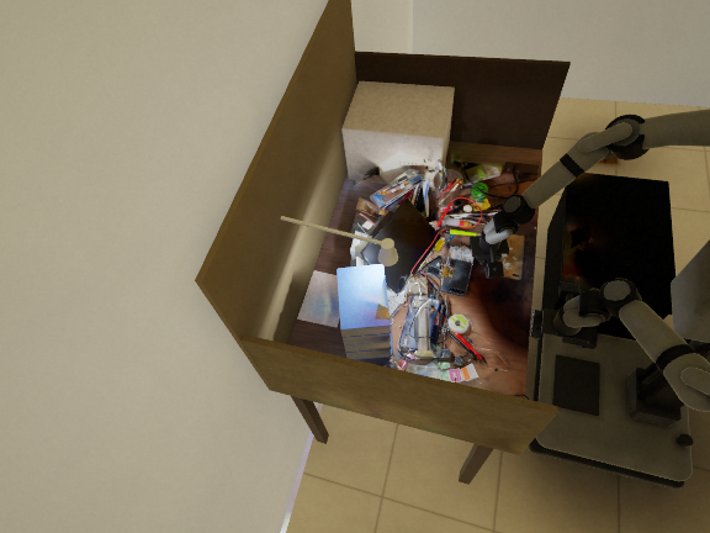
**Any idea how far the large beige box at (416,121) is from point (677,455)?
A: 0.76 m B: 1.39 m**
B

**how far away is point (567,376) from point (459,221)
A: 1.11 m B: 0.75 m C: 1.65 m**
B

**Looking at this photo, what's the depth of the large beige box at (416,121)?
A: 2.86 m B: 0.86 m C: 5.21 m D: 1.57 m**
D

